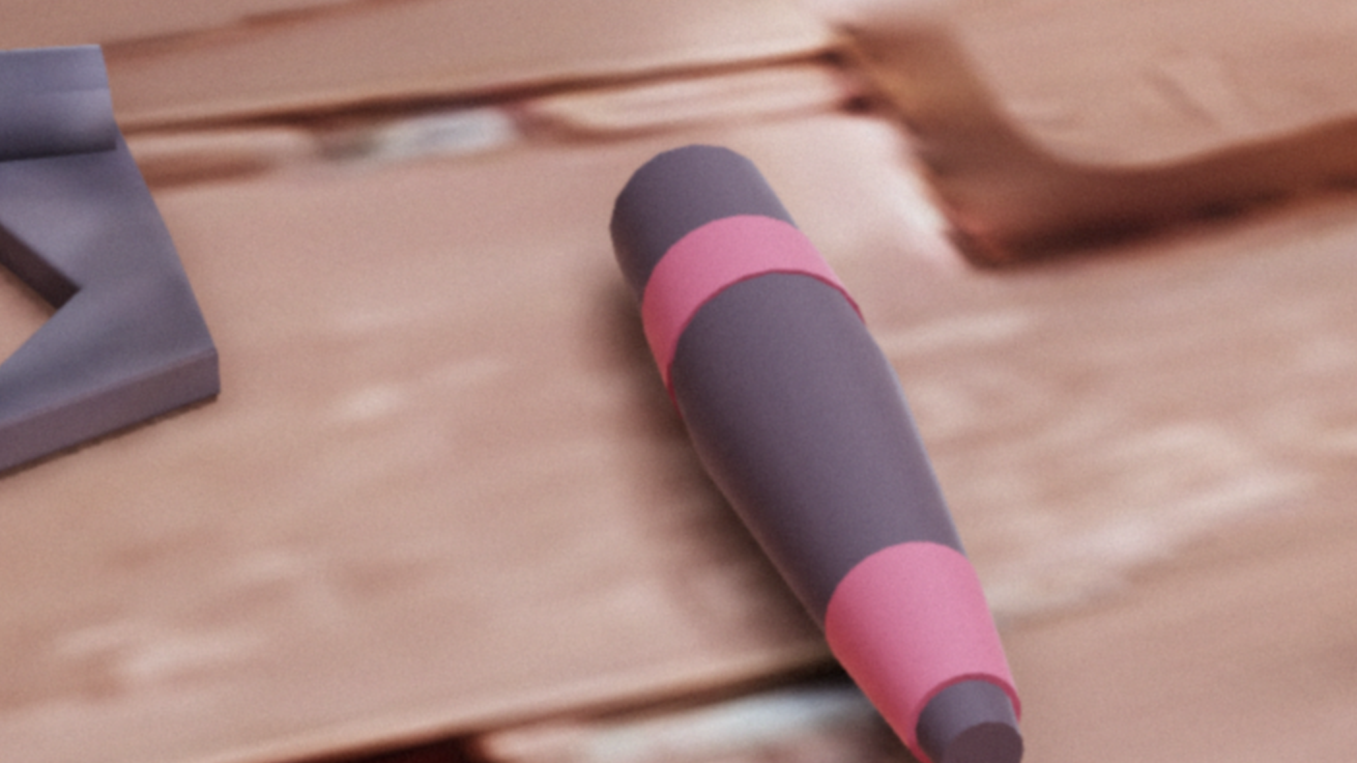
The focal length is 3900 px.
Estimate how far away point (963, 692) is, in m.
0.449
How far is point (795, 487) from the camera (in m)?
0.480
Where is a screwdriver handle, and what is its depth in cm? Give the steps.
Position in the image: (849, 549)
Edge pixels: (742, 519), (914, 419)
Span in the image = sqrt((914 - 742)**2 + (519 - 419)**2) = 199 px
Actual span ~ 2.5 cm
Depth = focal length * actual span / span in the image = 3900 * 2.5 / 199 = 49.0 cm
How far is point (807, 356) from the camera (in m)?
0.496
